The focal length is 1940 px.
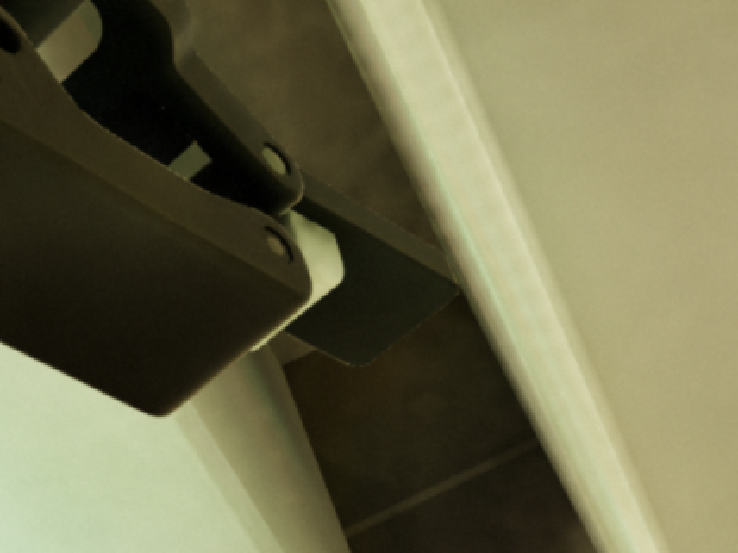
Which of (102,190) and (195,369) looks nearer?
(102,190)

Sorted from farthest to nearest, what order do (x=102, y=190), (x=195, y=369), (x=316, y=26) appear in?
(x=316, y=26), (x=195, y=369), (x=102, y=190)

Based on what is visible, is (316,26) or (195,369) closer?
(195,369)

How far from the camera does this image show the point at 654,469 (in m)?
0.563

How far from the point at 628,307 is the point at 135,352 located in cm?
30.5

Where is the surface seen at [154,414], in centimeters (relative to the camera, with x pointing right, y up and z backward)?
(-2.7, -1.7, -24.3)

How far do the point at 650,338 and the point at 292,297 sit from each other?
0.311 meters

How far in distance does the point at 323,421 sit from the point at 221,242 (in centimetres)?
122.7

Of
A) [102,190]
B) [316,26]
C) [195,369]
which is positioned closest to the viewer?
[102,190]

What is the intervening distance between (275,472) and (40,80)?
3.045 feet

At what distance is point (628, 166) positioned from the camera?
494 millimetres

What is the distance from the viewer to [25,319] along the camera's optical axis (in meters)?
0.225

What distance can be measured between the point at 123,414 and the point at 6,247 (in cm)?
59.1

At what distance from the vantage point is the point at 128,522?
834mm

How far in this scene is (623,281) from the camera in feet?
1.694

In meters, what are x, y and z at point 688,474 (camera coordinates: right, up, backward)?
(0.092, -0.057, -0.568)

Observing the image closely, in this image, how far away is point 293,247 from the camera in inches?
9.47

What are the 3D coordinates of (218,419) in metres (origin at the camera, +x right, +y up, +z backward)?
(-0.078, -0.074, -1.000)

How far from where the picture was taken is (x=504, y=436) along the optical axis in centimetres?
137.3

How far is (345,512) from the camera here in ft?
4.515

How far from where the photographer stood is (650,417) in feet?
1.803
